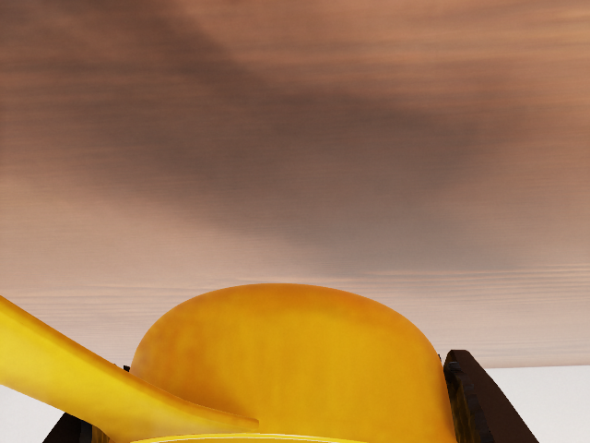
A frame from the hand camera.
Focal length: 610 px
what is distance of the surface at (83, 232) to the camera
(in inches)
9.6

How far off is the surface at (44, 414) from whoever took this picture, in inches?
25.5

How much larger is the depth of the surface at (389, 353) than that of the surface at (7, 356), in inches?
1.1

